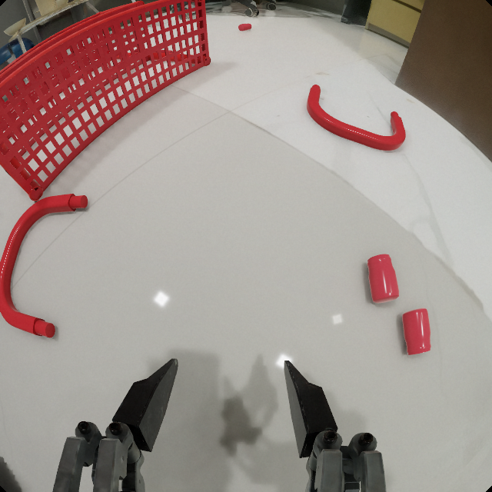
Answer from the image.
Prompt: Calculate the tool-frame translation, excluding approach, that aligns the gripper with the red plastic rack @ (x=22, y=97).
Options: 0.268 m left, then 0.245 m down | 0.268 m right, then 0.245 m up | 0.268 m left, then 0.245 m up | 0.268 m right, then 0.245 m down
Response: 0.268 m left, then 0.245 m up

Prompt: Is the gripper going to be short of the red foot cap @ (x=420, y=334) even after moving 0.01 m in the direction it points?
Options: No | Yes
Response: Yes

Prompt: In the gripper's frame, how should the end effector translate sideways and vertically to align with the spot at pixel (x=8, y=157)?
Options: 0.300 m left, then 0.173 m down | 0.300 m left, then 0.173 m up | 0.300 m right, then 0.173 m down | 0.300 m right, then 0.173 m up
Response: 0.300 m left, then 0.173 m up

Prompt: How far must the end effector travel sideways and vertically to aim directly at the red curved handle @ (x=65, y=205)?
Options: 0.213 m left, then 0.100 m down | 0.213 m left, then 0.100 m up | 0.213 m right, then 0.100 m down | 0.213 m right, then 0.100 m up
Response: 0.213 m left, then 0.100 m up

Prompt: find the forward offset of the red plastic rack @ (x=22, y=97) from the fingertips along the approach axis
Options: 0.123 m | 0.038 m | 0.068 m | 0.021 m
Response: 0.068 m

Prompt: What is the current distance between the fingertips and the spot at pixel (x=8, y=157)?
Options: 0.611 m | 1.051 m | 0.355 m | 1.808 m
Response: 0.355 m

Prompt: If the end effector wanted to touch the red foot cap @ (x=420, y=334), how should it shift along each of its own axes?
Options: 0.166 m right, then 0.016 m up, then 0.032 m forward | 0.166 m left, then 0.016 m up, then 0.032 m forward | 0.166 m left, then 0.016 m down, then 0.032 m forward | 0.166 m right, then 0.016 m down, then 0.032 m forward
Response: 0.166 m right, then 0.016 m down, then 0.032 m forward

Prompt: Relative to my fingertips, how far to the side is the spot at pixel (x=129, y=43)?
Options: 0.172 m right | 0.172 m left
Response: 0.172 m left

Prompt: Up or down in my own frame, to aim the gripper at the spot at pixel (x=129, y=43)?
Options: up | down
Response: up

